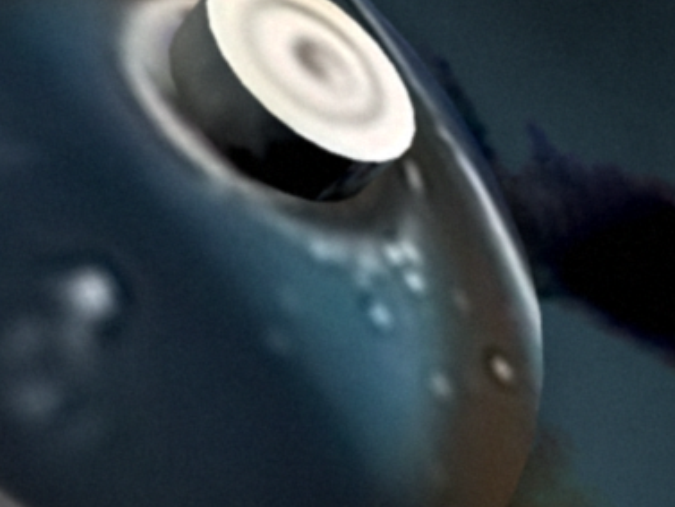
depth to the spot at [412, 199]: 15.6cm
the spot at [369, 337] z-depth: 12.7cm
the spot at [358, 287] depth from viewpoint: 13.2cm
